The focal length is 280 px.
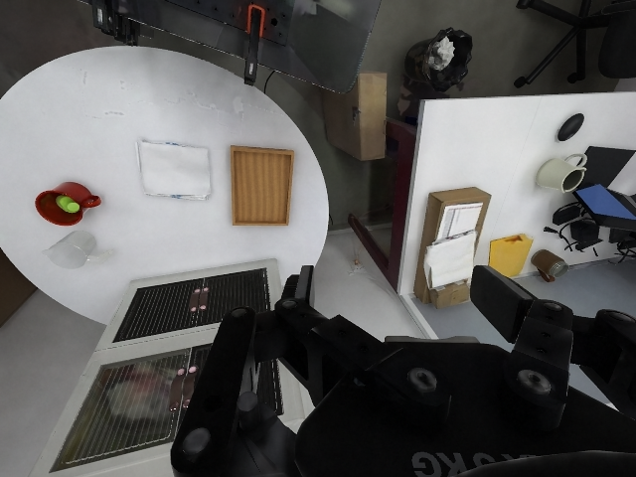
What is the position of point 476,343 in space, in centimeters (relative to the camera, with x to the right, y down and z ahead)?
(5.1, 3.4, 9.1)

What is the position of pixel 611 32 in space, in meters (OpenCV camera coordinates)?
(1.176, -0.826, 1.129)

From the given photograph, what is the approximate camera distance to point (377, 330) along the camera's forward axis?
1.11 m

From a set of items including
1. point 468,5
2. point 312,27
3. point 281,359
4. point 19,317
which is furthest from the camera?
point 468,5

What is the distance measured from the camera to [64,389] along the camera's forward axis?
0.93 meters

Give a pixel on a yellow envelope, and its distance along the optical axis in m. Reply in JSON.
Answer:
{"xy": [509, 249], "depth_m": 1.188}

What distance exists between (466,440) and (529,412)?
0.051 ft

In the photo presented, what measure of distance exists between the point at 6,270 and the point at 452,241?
1.82 m

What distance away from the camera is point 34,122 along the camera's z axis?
2.107 ft

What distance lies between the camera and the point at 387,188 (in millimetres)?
1784

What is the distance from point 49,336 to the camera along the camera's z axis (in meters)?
1.11

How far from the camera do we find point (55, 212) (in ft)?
2.30

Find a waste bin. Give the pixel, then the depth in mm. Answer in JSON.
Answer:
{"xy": [462, 58], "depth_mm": 1275}

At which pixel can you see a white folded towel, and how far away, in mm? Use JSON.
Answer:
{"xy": [171, 176], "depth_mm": 759}

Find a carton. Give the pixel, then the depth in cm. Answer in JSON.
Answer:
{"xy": [352, 117], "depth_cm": 112.9}

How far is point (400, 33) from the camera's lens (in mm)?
1369

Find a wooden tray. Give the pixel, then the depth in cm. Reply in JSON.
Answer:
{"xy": [257, 198], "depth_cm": 84.1}

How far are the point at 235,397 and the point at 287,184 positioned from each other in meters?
0.80

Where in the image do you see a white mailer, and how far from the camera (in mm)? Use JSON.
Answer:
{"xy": [444, 268], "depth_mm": 1027}

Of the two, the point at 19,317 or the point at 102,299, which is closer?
the point at 102,299

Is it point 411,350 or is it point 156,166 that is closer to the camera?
point 411,350

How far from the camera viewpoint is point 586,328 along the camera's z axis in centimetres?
10.3

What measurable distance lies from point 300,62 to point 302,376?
548 mm
